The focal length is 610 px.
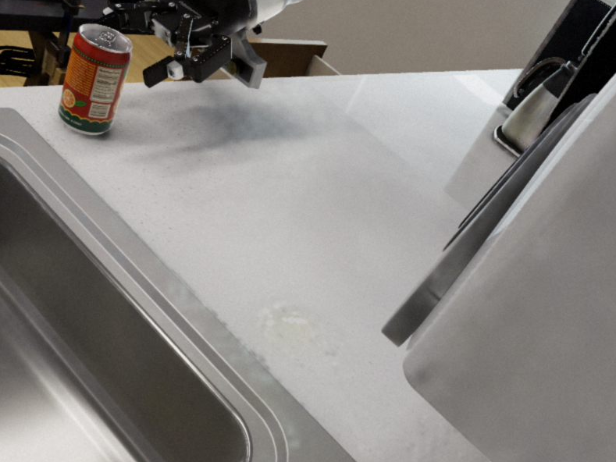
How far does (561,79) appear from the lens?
1247mm

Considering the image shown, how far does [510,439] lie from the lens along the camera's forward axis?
9.20 inches

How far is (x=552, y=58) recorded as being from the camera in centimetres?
132.1

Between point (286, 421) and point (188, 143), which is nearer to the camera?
point (286, 421)

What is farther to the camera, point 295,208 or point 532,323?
point 295,208

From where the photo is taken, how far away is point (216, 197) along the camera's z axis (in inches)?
27.20

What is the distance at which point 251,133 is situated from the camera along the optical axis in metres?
0.848

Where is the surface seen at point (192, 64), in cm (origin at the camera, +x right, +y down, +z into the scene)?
(-12.3, -17.8, 65.7)

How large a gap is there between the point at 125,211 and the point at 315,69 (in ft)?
3.110

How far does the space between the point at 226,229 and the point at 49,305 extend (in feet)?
0.610

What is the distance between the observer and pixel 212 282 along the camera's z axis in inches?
22.78

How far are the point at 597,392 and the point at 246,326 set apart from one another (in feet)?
1.243

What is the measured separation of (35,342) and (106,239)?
0.129 metres

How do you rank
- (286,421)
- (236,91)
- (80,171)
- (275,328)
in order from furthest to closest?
(236,91), (80,171), (275,328), (286,421)

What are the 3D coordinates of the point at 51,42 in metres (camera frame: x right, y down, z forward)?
(-0.381, -0.281, 0.929)

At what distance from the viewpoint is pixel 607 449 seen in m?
0.212

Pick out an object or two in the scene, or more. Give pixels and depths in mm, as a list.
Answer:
- red can (109, 59): 626 mm

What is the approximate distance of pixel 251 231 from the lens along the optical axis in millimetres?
670
